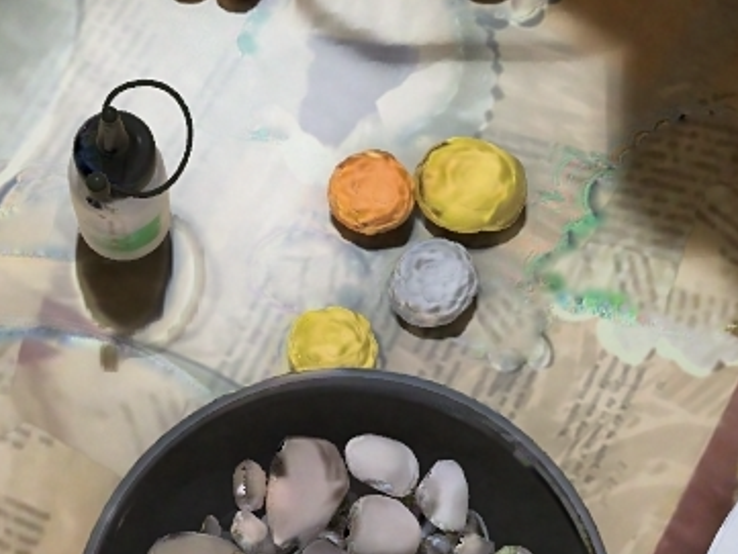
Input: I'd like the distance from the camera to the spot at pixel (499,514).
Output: 1.120 meters
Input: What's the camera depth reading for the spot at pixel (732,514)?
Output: 1.127 meters
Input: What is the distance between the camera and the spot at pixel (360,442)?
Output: 1.113 meters
